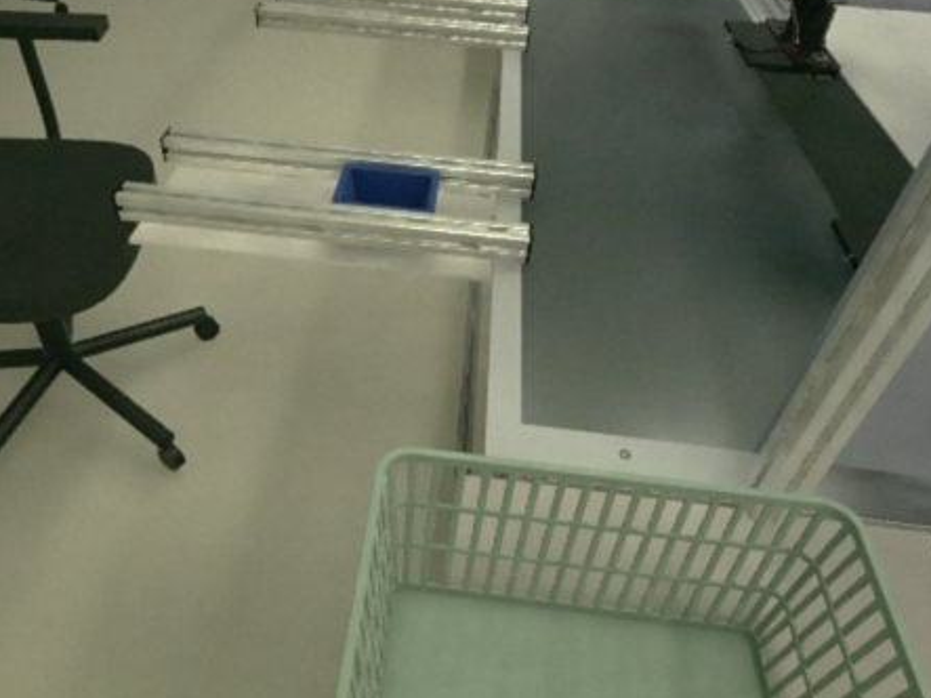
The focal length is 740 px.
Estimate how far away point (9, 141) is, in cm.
144.5
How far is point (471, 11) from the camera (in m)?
1.256
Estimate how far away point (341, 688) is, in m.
0.318
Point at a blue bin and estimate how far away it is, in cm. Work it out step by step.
Location: (419, 186)
Opposite edges: (336, 183), (436, 193)
Apparent size = sqrt((436 - 336)^2 + (193 - 183)^2) = 100 px
Real size ≈ 11.0 cm
Distance = focal length * real size / apparent size = 740 * 11.0 / 100 = 81.4 cm
